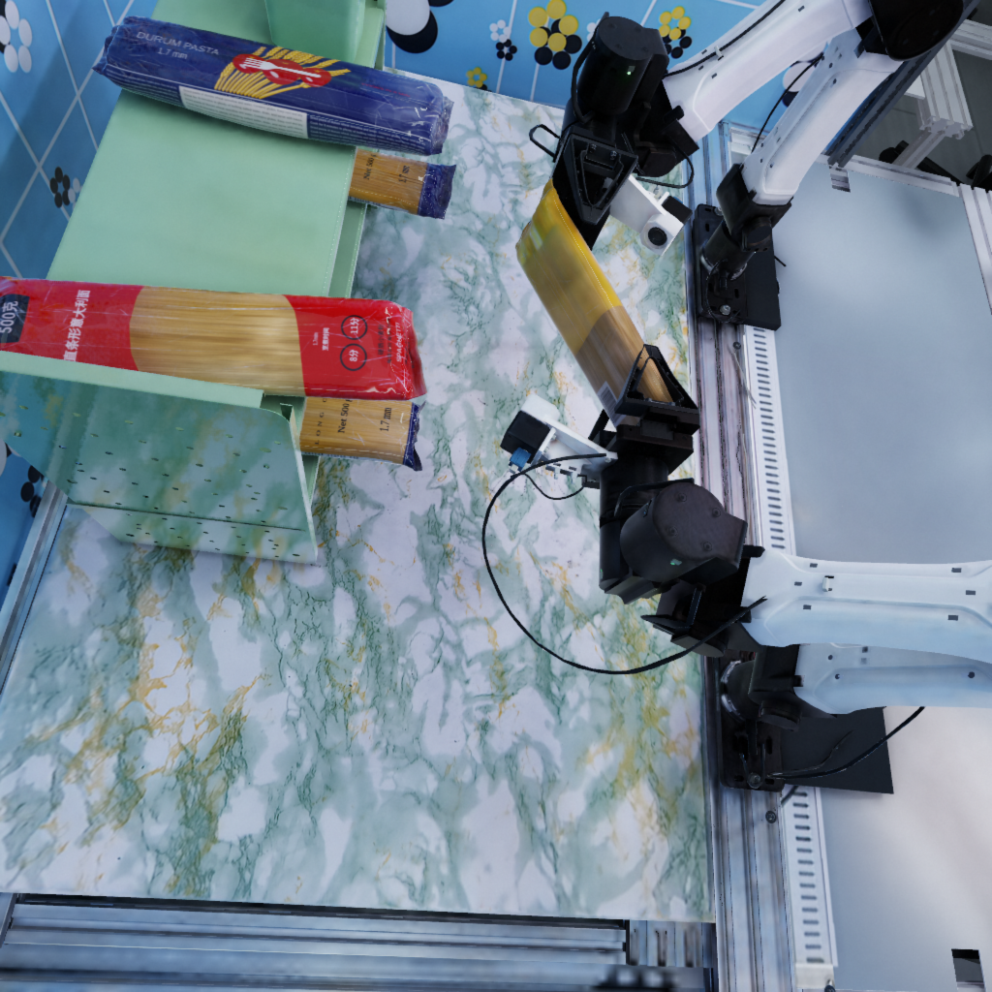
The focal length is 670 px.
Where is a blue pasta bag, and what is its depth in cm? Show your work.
Position in the image: (267, 81)
Endpoints: (263, 129), (281, 47)
Size in pixels = sqrt((281 - 263)**2 + (129 - 47)**2) = 84 px
Actual size ~ 7.2 cm
Depth = focal length * actual size / size in pixels = 670 * 7.2 / 84 = 57.4 cm
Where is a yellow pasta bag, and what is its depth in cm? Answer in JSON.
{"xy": [571, 302], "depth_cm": 61.6}
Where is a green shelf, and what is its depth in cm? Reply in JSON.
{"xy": [232, 476], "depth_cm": 49.3}
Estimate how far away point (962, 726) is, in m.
0.80
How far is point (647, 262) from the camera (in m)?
0.97
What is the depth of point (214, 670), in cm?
66.4
